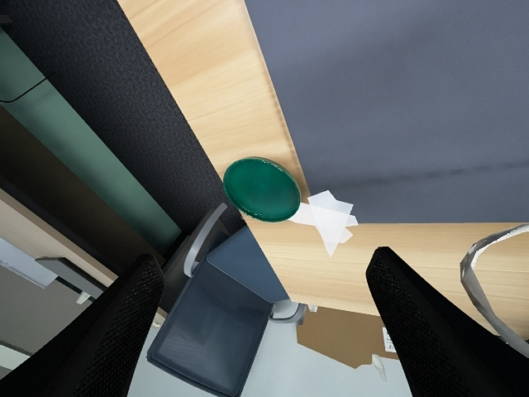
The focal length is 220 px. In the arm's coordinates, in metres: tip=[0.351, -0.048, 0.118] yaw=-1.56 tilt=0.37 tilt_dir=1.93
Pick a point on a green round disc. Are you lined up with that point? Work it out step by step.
Green round disc: pixel (280, 200)
Going straight down, the gripper lands at: (310, 143)
Offset right in the image ≈ -0.022 m
Offset up in the image ≈ -0.071 m
Image right, in the arm's axes = (cos(yaw), sin(yaw)) = (cos(-1.56), sin(-1.56)) = (0.011, -1.000)
Image up, in the arm's axes = (-sin(yaw), cos(yaw)) = (1.000, 0.011)
Move = offset right · image right + offset up · image up = -0.022 · (0.011, -1.000) + (-0.071) · (1.000, 0.011) = (-0.071, 0.021) m
Goal = tip + move = (0.351, -0.048) + (-0.071, 0.021) = (0.280, -0.027) m
Length of the move = √((-0.071)² + 0.021²) = 0.074 m
Lined up (within 0.02 m)? 0.074 ≥ 0.02, so no
